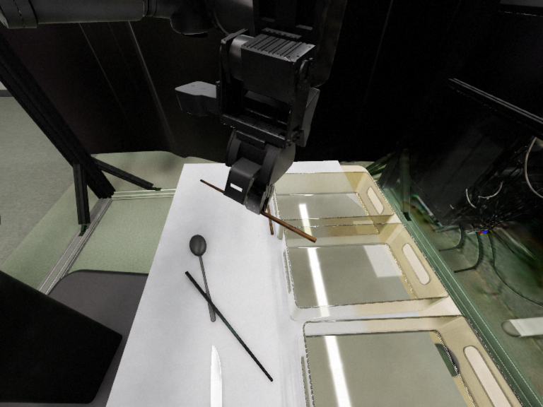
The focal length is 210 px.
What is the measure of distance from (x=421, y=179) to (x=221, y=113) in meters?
1.611

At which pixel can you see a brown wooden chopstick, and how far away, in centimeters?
(296, 230), 35.5 centimeters

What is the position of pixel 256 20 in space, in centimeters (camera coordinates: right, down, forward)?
(-1.6, -19.3, 22.4)

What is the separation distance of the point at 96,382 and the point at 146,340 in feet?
1.405

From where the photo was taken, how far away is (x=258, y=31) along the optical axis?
23.0 centimetres

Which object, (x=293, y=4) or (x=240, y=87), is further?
(x=240, y=87)

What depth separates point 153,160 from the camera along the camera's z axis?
1.787 meters

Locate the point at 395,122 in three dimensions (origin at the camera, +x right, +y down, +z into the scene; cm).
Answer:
(92.0, -60.0, 157.0)

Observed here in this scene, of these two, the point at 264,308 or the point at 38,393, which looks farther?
the point at 38,393

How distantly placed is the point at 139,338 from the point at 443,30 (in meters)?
1.855

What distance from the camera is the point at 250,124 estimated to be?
25.6 cm

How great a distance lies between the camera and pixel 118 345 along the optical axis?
64.3cm

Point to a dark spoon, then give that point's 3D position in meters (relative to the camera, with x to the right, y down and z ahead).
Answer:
[197,244], at (-0.164, 0.092, 0.469)

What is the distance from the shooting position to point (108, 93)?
155.1 centimetres

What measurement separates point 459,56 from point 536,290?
1.228 m

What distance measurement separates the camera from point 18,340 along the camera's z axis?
1.237ft

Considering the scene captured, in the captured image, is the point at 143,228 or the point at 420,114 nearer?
the point at 420,114

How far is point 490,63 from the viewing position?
0.968m

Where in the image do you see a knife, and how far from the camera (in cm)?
(218, 389), 30.7 cm

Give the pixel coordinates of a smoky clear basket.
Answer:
[336,286]

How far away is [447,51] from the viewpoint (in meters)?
0.977
